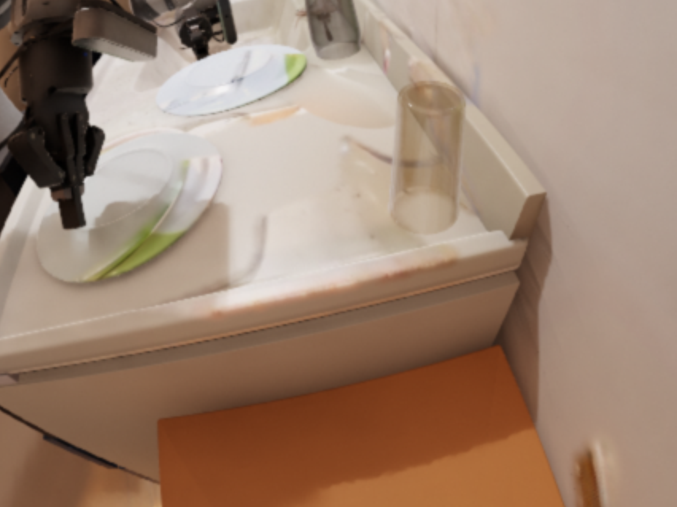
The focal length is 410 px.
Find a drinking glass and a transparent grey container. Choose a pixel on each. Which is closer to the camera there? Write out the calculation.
Drinking glass: pixel (425, 124), depth ≈ 27.6 cm
Transparent grey container: pixel (332, 23), depth ≈ 55.1 cm
Comparison: 27.6 < 55.1
Closer to the camera: drinking glass
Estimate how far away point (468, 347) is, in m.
0.44
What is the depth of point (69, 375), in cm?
32.3
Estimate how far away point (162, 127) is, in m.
0.52
